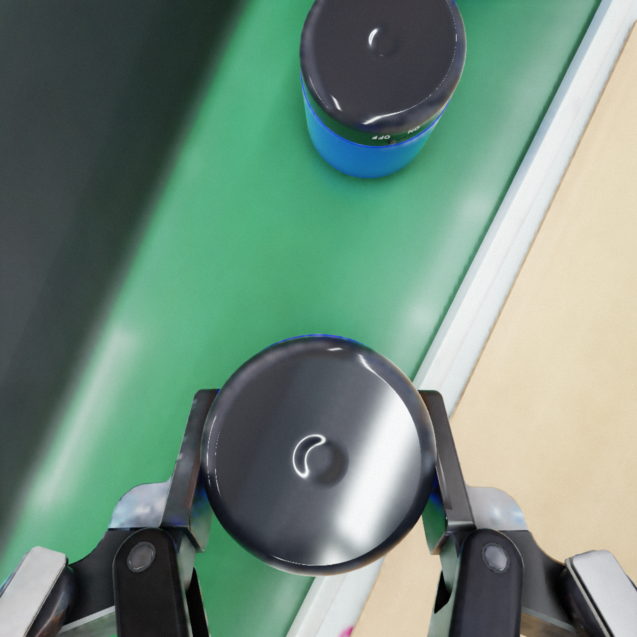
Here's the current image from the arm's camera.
The photo places the blue speaker at pixel (327, 478) at a depth of 93 mm.
Relative to the camera, pixel (473, 413) sits at a depth of 175 mm.
The camera sees pixel (273, 218) at a depth of 192 mm.
The actual distance between the blue speaker at pixel (327, 478) and pixel (473, 413) is close to 106 mm.
Seen from the camera, pixel (111, 469) lies at a depth of 200 mm.
The distance from the camera to pixel (46, 69) is 192 mm.
Relative to the camera, pixel (189, 0) sits at a depth of 189 mm.
